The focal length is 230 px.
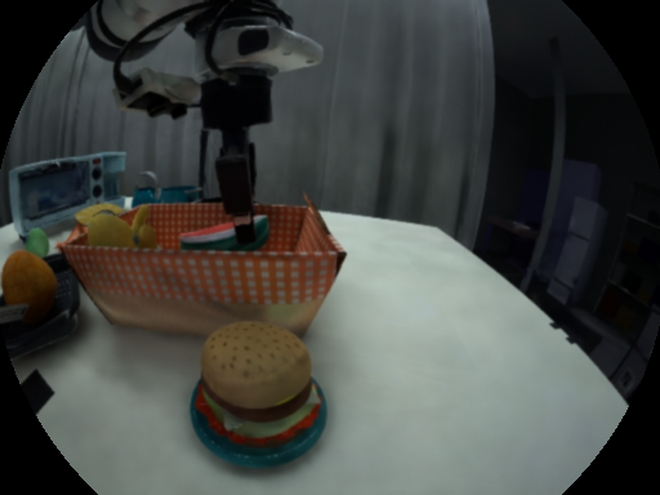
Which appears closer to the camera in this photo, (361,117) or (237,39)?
(237,39)

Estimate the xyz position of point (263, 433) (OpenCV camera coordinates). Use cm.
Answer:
(-3.5, 9.9, 9.3)

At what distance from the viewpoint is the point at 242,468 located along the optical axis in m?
0.089

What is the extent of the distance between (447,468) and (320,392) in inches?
4.37

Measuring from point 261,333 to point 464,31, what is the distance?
4.361 feet

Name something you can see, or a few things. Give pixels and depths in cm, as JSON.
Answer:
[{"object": "toy hamburger", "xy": [236, 378], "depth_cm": 9.2}]

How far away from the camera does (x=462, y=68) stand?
689mm

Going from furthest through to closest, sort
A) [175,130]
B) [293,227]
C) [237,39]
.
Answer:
1. [175,130]
2. [293,227]
3. [237,39]

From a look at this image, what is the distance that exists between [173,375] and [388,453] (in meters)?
0.174

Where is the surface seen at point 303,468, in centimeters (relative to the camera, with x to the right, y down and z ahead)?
(-1.6, 13.5, 9.7)

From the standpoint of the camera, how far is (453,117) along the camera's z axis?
77.1cm

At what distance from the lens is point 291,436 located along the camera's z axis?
0.104 metres

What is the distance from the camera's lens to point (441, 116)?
775 millimetres

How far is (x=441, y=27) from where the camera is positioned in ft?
2.049

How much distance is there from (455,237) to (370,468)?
1.084 metres

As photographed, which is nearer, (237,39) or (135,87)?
(135,87)

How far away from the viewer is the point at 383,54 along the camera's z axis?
688mm

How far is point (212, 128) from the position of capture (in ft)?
0.582
